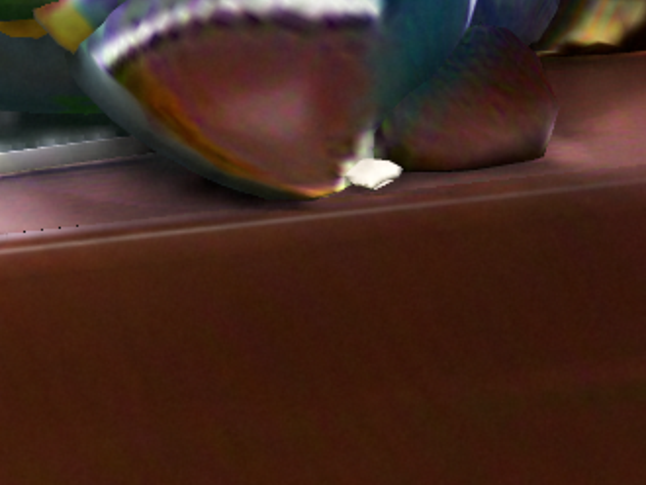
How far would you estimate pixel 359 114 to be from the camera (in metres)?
0.292

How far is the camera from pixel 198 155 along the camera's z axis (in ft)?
0.905

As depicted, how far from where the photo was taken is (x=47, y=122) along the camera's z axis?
1.041ft

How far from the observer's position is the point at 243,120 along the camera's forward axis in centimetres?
27.8

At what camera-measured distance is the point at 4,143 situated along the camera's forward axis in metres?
0.305

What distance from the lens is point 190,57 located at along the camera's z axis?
0.908 ft

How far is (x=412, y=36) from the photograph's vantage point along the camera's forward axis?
293 mm

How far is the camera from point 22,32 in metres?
0.287
